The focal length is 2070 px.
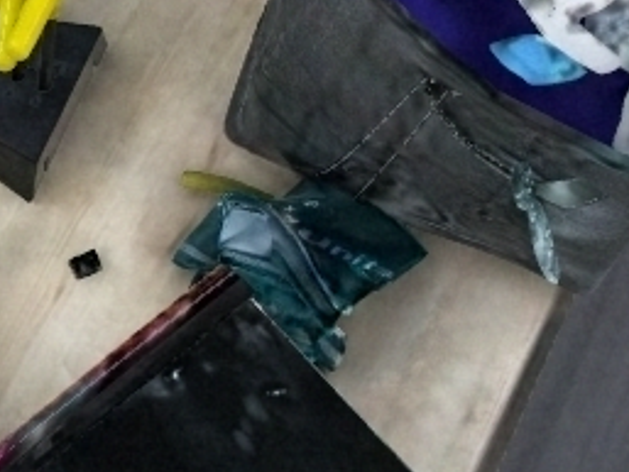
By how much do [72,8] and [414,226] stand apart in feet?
1.080

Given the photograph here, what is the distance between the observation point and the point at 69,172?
5.290ft

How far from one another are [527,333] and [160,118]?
33.4 cm

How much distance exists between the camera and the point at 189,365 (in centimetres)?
126.0

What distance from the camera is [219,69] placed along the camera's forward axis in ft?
5.477

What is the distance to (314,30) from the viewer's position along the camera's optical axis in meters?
1.455

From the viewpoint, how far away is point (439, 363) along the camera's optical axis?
1602 mm

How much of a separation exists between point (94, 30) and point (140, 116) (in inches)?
3.15

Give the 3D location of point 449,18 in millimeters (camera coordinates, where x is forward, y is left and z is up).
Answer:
(1495, -96, 156)

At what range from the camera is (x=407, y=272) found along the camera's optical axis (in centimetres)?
162.7

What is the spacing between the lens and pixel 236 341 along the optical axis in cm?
127.2

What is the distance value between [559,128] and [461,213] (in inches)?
7.73

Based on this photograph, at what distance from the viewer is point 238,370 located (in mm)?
1265

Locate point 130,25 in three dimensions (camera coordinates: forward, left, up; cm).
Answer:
(167.2, 14.9, 17.1)

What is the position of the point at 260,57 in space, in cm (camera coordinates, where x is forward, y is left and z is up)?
(155.0, 4.0, 13.4)

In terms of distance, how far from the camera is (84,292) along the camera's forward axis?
5.169 ft
